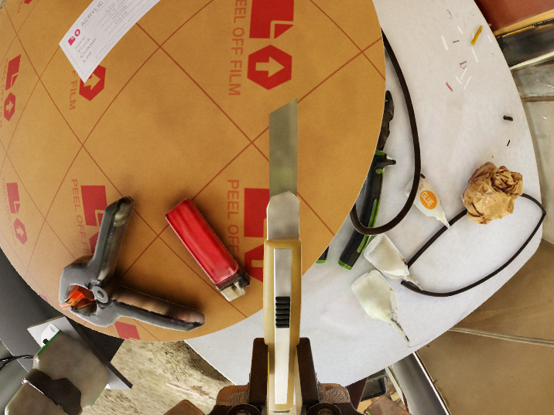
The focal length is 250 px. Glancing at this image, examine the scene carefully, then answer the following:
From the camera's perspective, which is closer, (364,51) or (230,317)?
(364,51)

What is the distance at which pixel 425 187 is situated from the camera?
226 mm

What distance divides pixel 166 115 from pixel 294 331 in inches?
5.82

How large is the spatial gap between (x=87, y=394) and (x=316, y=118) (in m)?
0.547

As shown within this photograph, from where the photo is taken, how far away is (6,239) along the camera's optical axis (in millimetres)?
172

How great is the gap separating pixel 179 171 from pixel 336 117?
109 millimetres

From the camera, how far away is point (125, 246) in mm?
172

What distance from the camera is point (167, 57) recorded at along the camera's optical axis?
0.136m

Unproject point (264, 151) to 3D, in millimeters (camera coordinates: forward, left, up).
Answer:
(155, 8, 36)

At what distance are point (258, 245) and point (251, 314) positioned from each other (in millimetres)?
62

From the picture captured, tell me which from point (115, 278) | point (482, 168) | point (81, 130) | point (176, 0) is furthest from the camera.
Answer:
point (482, 168)

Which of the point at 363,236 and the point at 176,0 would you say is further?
the point at 363,236

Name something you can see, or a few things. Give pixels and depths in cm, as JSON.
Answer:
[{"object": "red lighter", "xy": [225, 281], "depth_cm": 16.6}, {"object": "crumpled brown paper ball", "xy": [485, 186], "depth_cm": 19.6}, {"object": "black power cord", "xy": [413, 193], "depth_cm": 21.4}, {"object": "black spring clamp", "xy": [105, 288], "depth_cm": 15.6}, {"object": "yellow utility knife", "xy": [281, 135], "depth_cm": 7.8}]

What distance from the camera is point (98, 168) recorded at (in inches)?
6.11

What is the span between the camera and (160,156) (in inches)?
6.07

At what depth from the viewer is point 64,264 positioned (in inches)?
7.00

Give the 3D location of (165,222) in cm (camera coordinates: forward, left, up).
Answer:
(16.7, 8.0, -1.1)

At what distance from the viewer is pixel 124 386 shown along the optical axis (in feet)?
1.111
